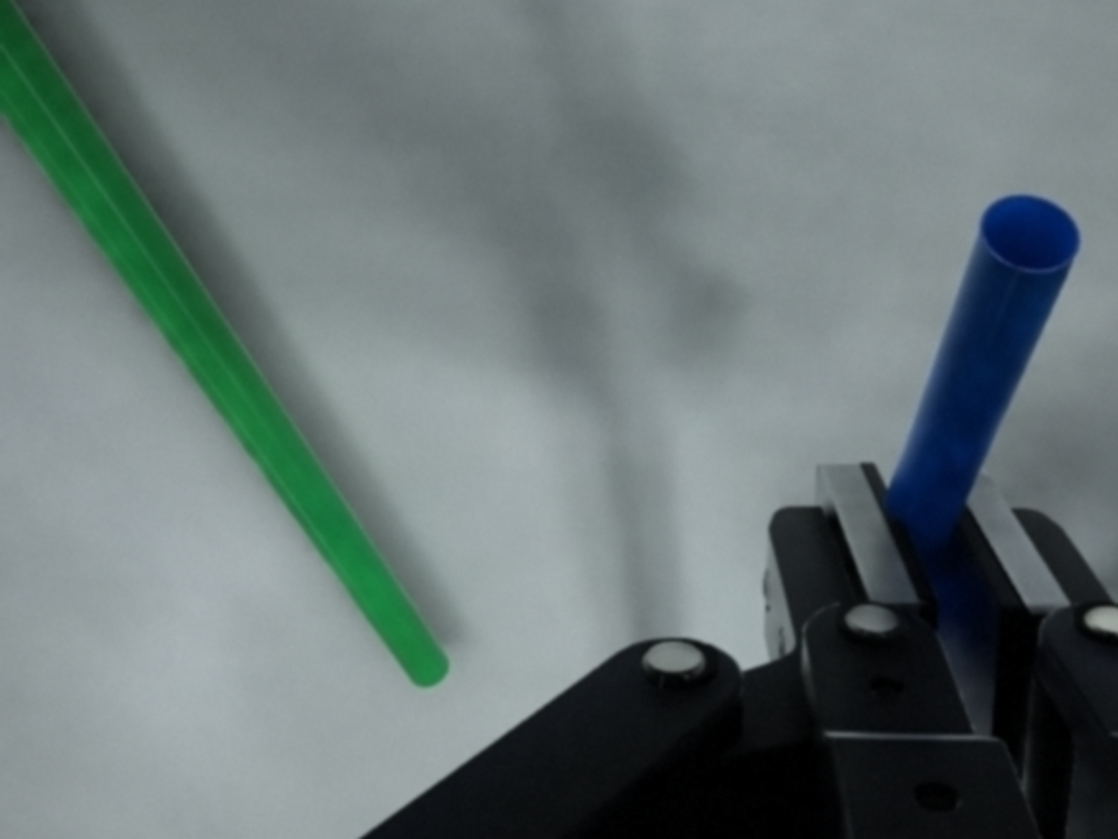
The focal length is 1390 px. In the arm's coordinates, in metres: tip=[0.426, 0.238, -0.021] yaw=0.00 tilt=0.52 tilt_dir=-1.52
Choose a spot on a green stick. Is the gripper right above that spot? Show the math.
Green stick: pixel (240, 389)
Going straight down, the gripper lands at: (842, 305)
Error right in the image ~ -0.084 m
Error up in the image ~ -0.007 m
Image right, in the arm's axes = (cos(yaw), sin(yaw)) = (cos(0.00), sin(0.00)) = (1.000, 0.000)
Image up, in the arm's axes = (-sin(yaw), cos(yaw)) = (0.000, 1.000)
Move = error right * image right + error up * image up = -0.084 * (1.000, 0.000) + (-0.007) * (0.000, 1.000) = (-0.084, -0.007) m
Target = tip + move = (0.426, 0.238) + (-0.084, -0.007) = (0.342, 0.231) m
Distance to move = sqrt((-0.084)**2 + (-0.007)**2) = 0.084 m
Lined up (within 0.02 m)? 0.084 >= 0.02, so no
